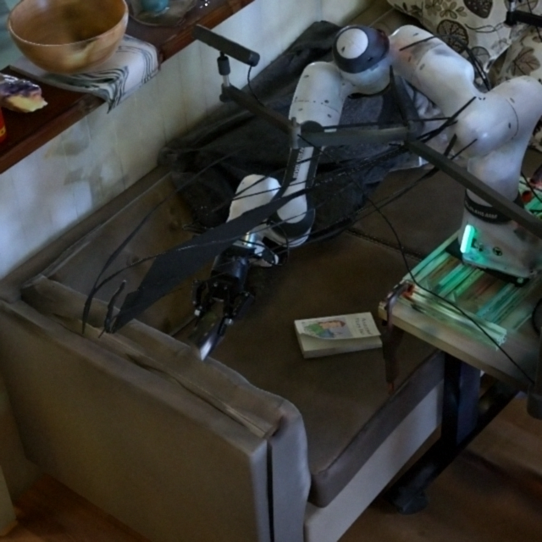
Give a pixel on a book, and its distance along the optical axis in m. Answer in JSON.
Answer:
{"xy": [340, 329], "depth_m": 3.106}

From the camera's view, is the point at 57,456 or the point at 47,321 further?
the point at 57,456

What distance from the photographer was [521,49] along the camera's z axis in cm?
366.3

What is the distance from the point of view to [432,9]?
3634 millimetres

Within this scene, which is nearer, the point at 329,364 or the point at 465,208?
the point at 465,208

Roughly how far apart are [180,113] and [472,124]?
985 mm

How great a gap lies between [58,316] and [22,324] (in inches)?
3.37

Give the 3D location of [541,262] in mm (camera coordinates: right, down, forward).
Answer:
(594, -20, 2774)

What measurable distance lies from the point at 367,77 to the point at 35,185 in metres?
0.82

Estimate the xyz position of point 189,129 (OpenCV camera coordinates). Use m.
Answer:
(-0.216, -0.375, 3.341)

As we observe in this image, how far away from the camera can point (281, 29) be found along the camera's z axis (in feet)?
11.51

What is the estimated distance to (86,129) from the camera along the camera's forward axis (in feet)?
9.89

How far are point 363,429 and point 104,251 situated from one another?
744 mm

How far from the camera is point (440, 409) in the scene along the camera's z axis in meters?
3.27

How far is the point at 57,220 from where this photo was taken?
10.018 feet

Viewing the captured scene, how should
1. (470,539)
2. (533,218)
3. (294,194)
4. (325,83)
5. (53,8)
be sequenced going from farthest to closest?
(470,539) > (53,8) > (325,83) > (294,194) > (533,218)

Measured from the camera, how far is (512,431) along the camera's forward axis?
135.59 inches

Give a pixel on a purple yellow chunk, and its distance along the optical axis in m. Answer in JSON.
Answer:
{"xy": [18, 96], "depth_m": 2.762}

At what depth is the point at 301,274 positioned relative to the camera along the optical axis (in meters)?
3.33
